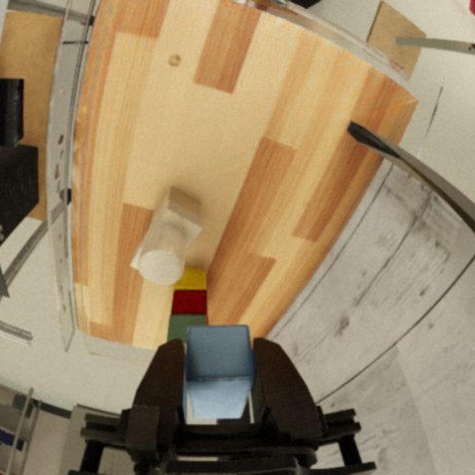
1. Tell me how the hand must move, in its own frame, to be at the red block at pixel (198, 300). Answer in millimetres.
Left 13 mm, then down 46 mm, then forward 101 mm
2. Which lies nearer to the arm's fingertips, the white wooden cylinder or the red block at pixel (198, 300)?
The white wooden cylinder
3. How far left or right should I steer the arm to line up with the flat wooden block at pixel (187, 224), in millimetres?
Left 19 mm
